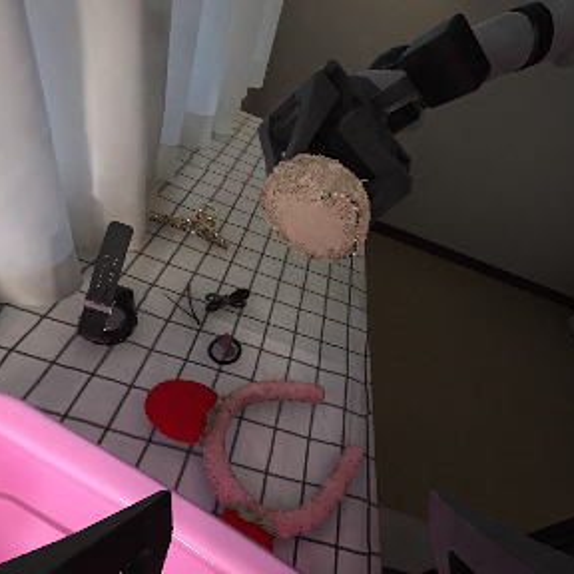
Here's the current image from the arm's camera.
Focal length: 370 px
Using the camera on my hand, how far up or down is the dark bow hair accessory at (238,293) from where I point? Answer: Roughly 0.005 meters up.
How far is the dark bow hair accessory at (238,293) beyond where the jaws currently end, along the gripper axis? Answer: 0.412 meters from the fingertips.
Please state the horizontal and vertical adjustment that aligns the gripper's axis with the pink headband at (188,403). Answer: Shift 0.111 meters left and 0.074 meters down.
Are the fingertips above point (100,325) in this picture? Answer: Nope.
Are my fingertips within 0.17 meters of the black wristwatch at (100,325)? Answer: nope
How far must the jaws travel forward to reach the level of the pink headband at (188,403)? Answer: 0.235 meters along the approach axis.
